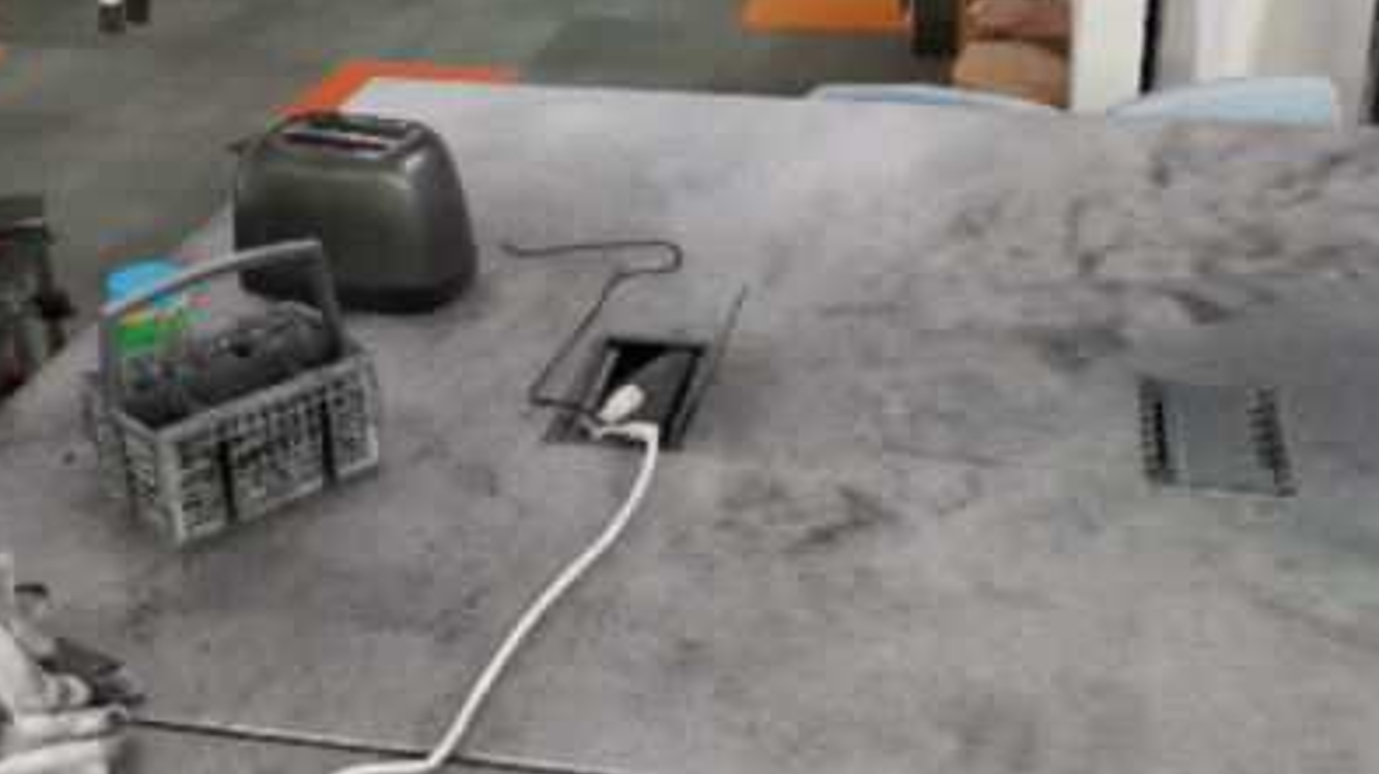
**Is the width of the grey cutlery basket located at column 201, row 425 above 20 cm?
a. No b. Yes**
b. Yes

**As seen in the photo, which lies farther from the camera: the grey cutlery basket located at column 201, row 425 or the dark grey toaster located at column 411, row 232?
a. the dark grey toaster b. the grey cutlery basket**
a. the dark grey toaster

